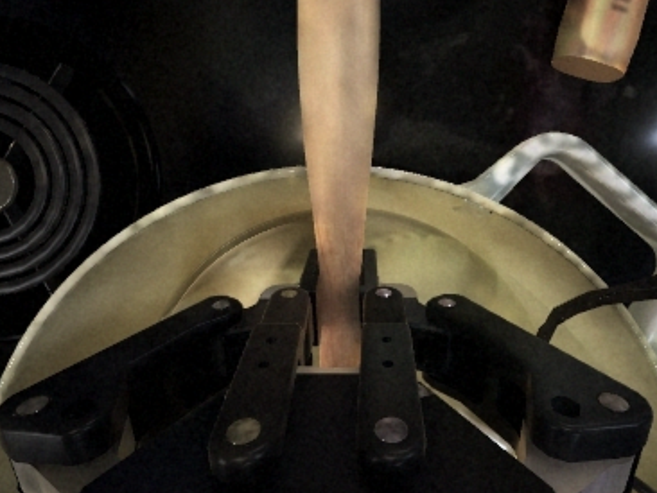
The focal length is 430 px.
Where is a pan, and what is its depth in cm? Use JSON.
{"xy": [621, 9], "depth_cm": 19.4}
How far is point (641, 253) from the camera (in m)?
0.262
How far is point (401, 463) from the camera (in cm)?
6.9
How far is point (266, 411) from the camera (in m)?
0.078
